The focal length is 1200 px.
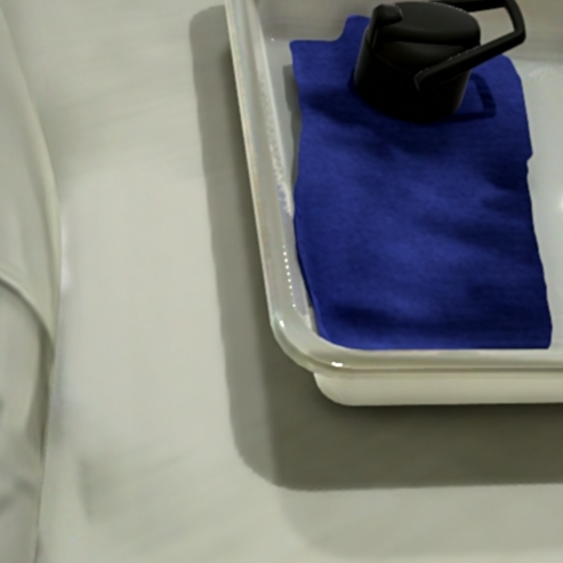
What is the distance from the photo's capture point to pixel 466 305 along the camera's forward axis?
1.562ft

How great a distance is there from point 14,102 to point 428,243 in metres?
0.178

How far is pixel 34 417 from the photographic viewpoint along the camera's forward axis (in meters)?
0.388

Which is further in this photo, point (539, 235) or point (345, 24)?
point (345, 24)

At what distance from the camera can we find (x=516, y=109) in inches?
22.49

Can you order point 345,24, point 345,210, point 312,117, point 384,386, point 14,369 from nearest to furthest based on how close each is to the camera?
point 14,369 < point 384,386 < point 345,210 < point 312,117 < point 345,24

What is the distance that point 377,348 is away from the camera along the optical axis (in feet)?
1.486

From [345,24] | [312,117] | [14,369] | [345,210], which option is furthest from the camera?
[345,24]

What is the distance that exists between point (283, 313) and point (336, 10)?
0.254 metres

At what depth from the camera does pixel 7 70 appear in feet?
1.630

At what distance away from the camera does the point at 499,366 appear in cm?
40.7

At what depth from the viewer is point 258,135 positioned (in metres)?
0.468

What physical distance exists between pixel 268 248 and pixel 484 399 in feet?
0.345

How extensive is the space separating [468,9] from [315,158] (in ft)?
0.365

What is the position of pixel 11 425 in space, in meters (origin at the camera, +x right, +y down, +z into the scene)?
(-0.082, 0.043, 0.373)

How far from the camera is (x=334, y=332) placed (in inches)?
17.95

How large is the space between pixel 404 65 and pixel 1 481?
0.272 m

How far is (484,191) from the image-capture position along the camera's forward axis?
525mm

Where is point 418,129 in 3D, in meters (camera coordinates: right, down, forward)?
(0.064, -0.070, 0.550)

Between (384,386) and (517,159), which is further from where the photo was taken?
(517,159)

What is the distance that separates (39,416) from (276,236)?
0.104 m

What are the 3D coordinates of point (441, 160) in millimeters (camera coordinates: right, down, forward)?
(72, -55, 536)

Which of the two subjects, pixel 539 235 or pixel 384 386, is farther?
pixel 539 235
